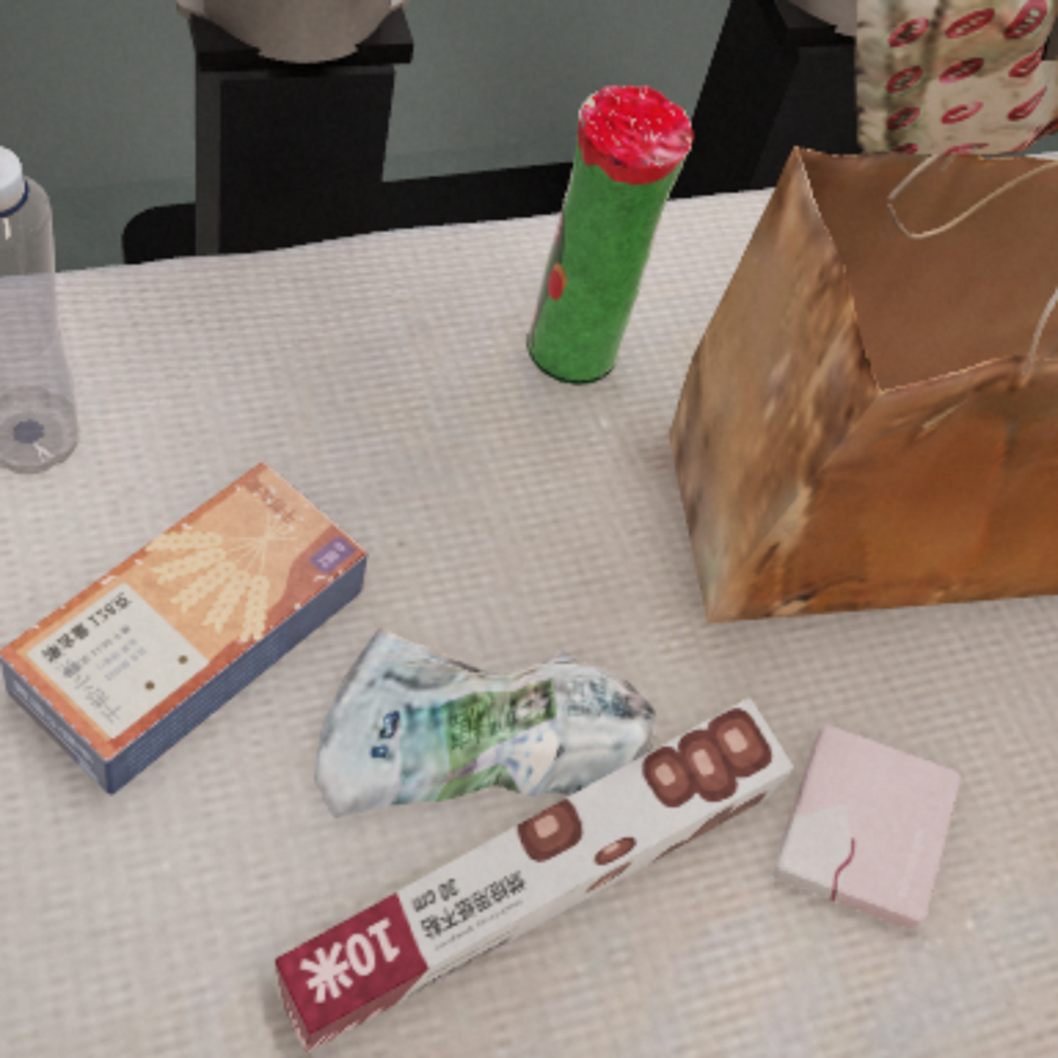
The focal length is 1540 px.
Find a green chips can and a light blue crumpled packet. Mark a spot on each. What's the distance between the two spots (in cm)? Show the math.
Green chips can: at (613, 230), depth ≈ 95.9 cm
Light blue crumpled packet: at (519, 723), depth ≈ 88.0 cm
Offset in the image plane ≈ 30.2 cm
Depth offset = 95.9 − 88.0 = 7.9 cm
Total distance = √(offset in the image plane² + depth offset²) = √(30.2² + 7.9²) = 31.2 cm
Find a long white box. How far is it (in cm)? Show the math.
Location: (546, 872)
Edges: (284, 1010), (773, 738)
Apparent span = √((773 − 284)² + (1010 − 738)²) = 560 px
Actual span ≈ 31.9 cm
Depth = focal length × actual span ÷ apparent span = 1540 × 31.9 ÷ 560 = 87.7 cm
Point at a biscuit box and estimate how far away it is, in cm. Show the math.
Location: (155, 615)
Edges: (44, 732), (319, 509)
Apparent span = √((319 − 44)² + (732 − 509)²) = 354 px
Actual span ≈ 20.4 cm
Depth = focal length × actual span ÷ apparent span = 1540 × 20.4 ÷ 354 = 88.7 cm
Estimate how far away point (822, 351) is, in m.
0.833
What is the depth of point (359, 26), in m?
1.216
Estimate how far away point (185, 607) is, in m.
0.880
